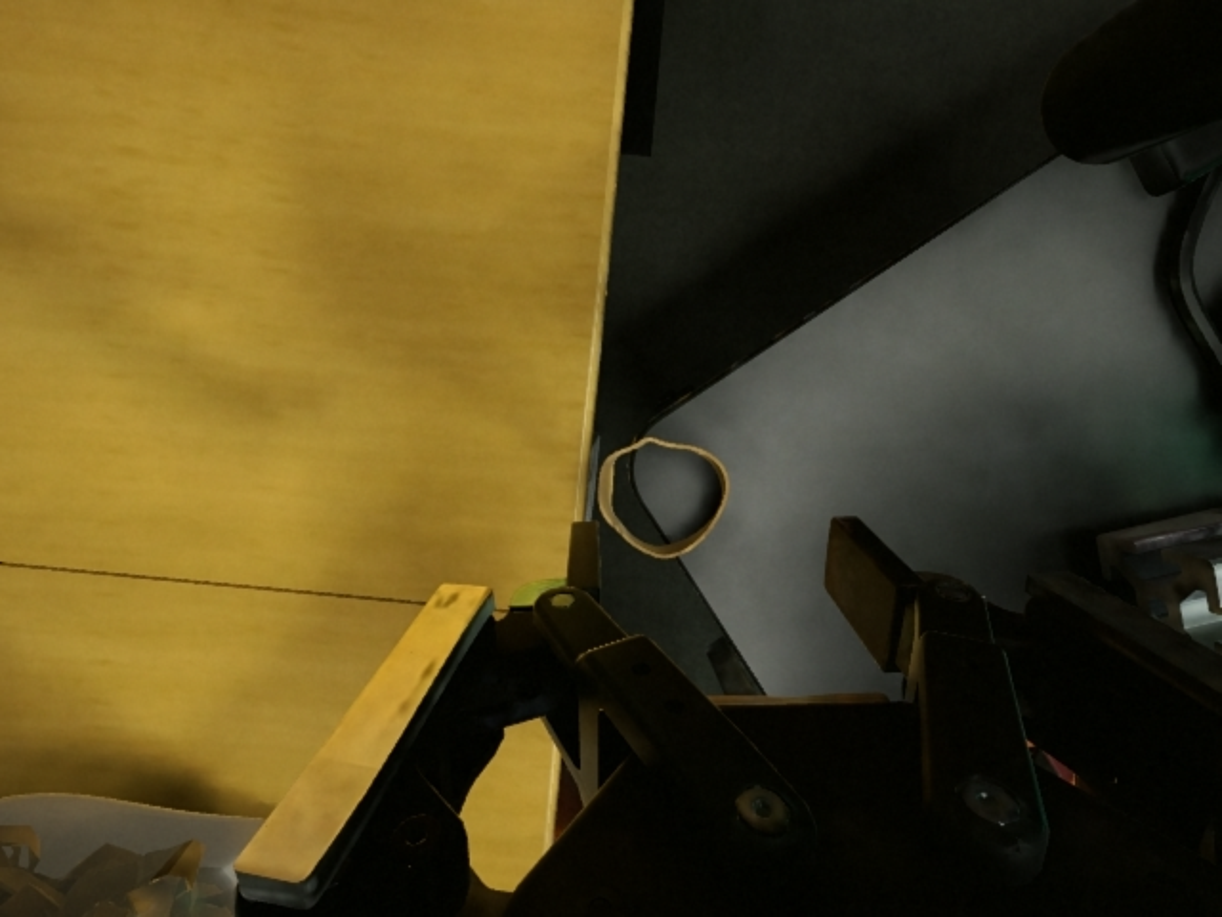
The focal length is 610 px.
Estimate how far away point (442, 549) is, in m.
0.216
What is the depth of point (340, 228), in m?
0.209
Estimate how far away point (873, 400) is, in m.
0.212
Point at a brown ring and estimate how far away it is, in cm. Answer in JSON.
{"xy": [667, 551], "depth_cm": 20.7}
